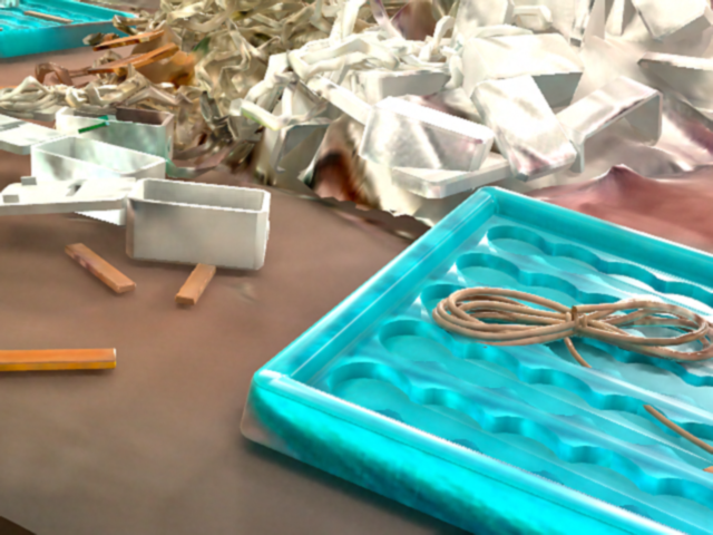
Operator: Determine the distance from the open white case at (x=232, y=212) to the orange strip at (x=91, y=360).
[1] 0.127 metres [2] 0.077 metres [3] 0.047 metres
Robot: 3
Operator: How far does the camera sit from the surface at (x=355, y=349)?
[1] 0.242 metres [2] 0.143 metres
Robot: 2
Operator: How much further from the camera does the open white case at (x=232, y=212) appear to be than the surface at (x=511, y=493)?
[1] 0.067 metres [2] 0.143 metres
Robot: 1
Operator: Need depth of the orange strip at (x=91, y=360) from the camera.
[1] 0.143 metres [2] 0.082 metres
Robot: 1
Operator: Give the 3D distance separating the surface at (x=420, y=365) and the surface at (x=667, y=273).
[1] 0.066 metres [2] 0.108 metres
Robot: 1
